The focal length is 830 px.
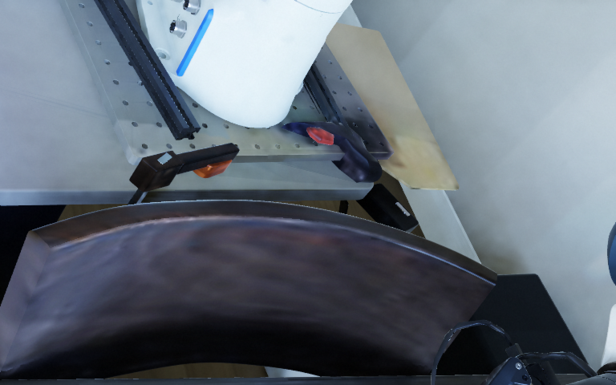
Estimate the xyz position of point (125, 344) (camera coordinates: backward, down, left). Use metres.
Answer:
(-0.692, 0.126, 0.152)

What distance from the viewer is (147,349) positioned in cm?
71.5

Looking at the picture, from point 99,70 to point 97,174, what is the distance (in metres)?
0.12

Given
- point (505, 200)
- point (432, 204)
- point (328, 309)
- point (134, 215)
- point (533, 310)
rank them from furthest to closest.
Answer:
point (432, 204) > point (505, 200) > point (533, 310) > point (328, 309) > point (134, 215)

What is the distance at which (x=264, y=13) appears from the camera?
2.466ft

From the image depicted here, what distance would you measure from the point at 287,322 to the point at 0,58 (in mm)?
349

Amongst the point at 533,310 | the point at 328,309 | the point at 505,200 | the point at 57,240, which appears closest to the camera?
the point at 57,240

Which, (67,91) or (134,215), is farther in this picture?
(67,91)

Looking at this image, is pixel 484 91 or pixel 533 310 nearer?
pixel 533 310

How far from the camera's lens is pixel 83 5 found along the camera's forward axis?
0.81 meters

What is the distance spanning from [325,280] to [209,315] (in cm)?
11.1

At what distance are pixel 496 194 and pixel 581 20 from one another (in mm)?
488

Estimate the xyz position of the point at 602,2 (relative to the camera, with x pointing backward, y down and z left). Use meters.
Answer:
(-1.999, -0.458, -0.708)

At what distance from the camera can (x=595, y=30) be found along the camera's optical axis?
79.00 inches

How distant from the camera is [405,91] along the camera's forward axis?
1079 millimetres

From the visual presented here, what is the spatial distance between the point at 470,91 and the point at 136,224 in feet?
6.02

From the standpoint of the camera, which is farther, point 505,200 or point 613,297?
point 505,200

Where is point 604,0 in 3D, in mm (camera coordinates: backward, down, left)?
(-1996, -461, -711)

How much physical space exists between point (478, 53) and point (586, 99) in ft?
1.30

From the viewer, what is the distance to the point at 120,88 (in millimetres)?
757

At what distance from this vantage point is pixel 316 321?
0.80 m

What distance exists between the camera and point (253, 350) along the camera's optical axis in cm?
79.2

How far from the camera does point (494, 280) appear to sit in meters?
0.79
